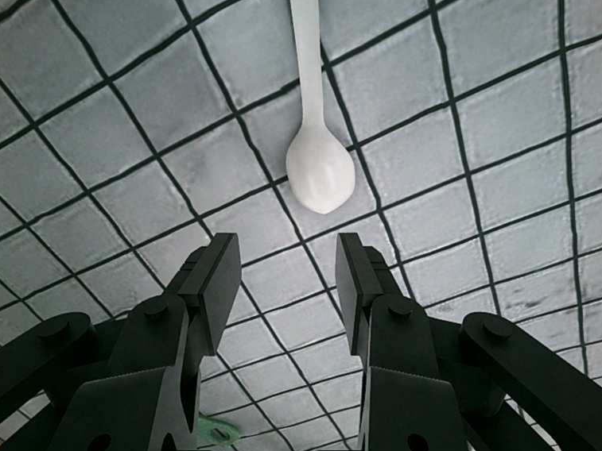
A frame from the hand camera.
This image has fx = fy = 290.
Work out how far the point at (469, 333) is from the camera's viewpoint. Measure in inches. 2.3
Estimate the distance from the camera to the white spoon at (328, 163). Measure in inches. 5.4
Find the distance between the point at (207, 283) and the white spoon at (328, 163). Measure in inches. 3.4
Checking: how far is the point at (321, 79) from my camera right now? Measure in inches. 5.1
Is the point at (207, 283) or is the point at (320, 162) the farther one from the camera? point at (320, 162)
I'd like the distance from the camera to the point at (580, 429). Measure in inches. 1.6
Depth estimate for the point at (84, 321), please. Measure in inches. 2.4
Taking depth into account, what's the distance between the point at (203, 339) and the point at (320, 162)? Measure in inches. 3.7
